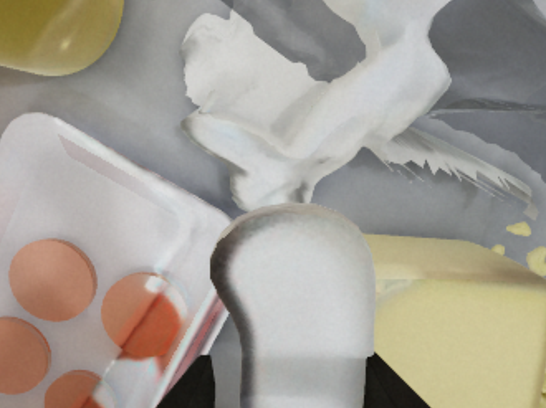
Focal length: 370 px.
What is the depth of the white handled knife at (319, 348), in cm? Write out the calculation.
Real size: about 3.3 cm
Edges: (241, 348), (373, 348)
Apparent size = 373 - 241 = 132 px
Distance from the camera = focal length * real size / apparent size = 370 * 3.3 / 132 = 9.2 cm
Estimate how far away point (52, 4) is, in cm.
13.8
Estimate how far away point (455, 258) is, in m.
0.16
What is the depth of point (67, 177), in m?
0.20
